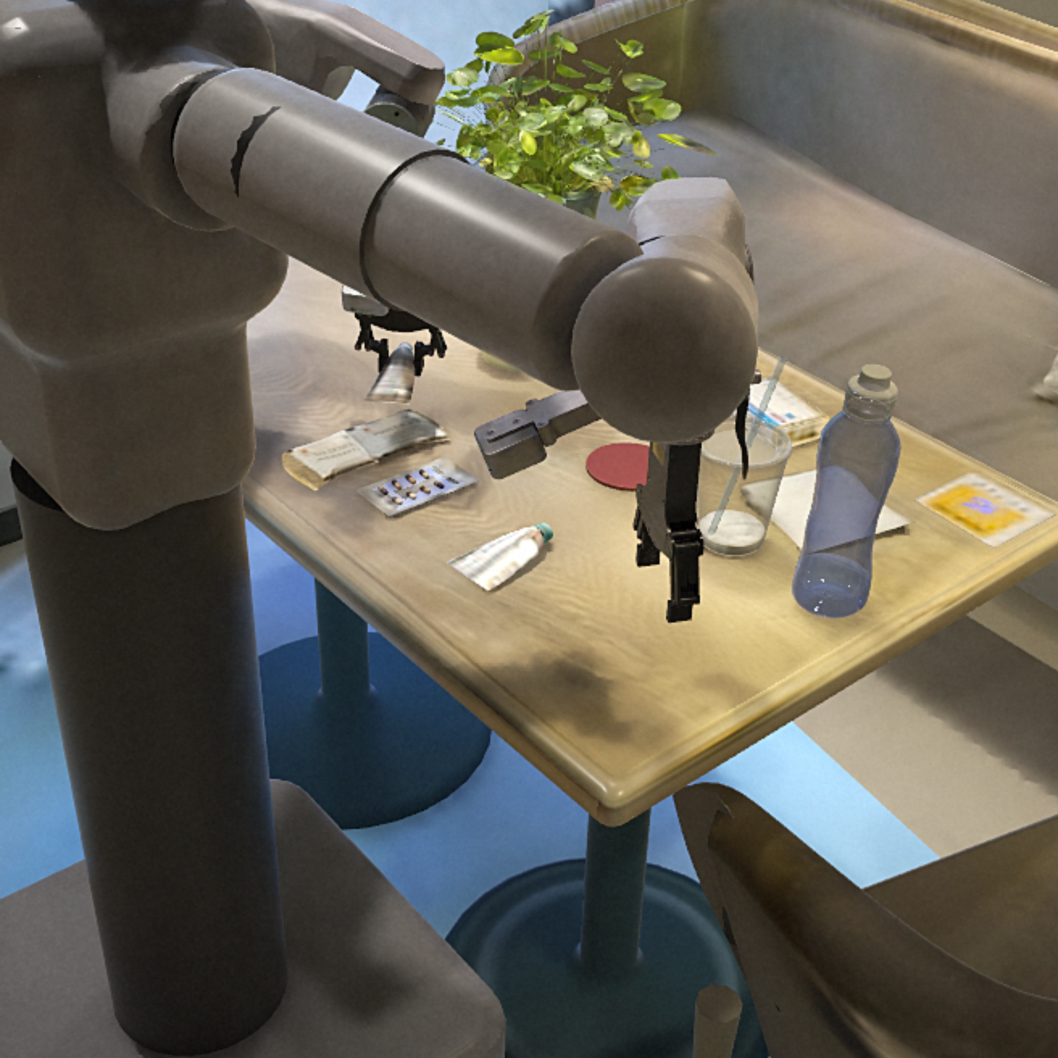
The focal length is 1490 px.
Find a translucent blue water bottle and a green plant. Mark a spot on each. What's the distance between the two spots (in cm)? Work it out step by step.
Translucent blue water bottle: at (823, 568), depth ≈ 128.9 cm
Green plant: at (558, 158), depth ≈ 189.1 cm
Offset in the image plane ≈ 55.1 cm
Depth offset = 189.1 − 128.9 = 60.2 cm
Distance = √(offset in the image plane² + depth offset²) = √(55.1² + 60.2²) = 81.6 cm
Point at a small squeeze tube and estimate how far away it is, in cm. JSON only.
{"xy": [397, 374], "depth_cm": 152.2}
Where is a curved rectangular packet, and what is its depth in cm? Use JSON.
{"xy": [376, 434], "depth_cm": 153.7}
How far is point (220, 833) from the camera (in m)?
1.29
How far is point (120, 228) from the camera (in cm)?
93.1
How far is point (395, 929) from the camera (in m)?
1.56
